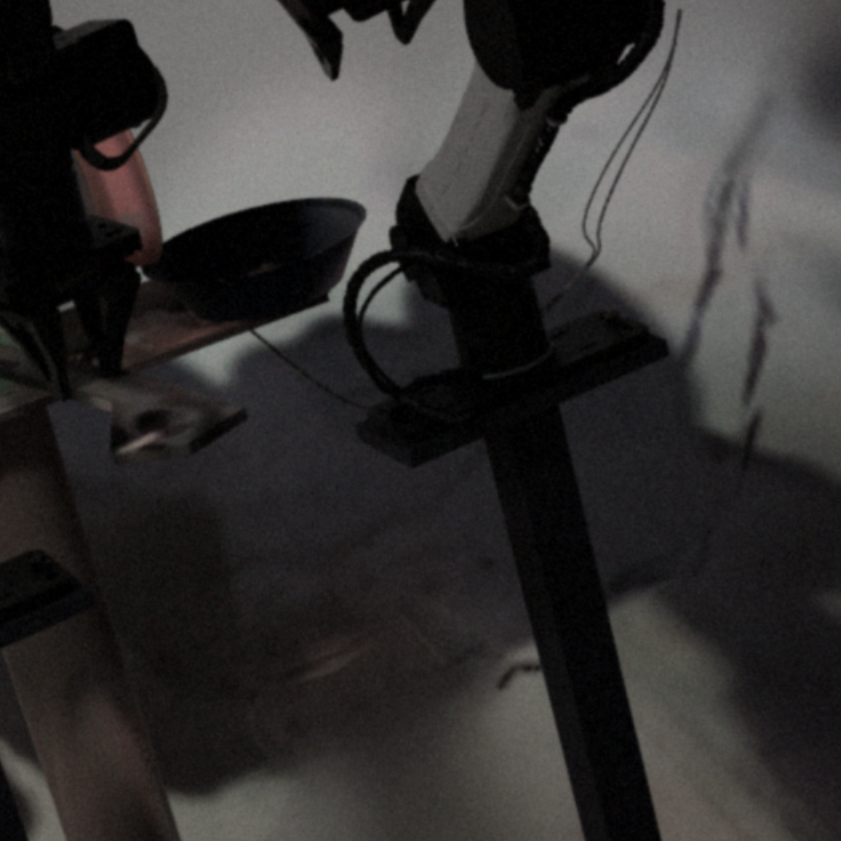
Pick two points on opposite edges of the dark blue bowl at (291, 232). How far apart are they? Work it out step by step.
Real size ≈ 16.2 cm
Edges: (161, 286), (356, 237)
Size in pixels = √((356 - 161)² + (286 - 237)²) = 201 px
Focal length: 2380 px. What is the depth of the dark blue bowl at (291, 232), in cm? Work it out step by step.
Distance from the camera = focal length · real size / size in pixels = 2380 · 16.2 / 201 = 191.8 cm
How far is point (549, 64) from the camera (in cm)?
136.8
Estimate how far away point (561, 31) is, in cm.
135.8
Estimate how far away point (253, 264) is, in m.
2.041
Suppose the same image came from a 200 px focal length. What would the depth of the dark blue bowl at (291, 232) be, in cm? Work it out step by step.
Distance from the camera = focal length · real size / size in pixels = 200 · 16.2 / 201 = 16.1 cm
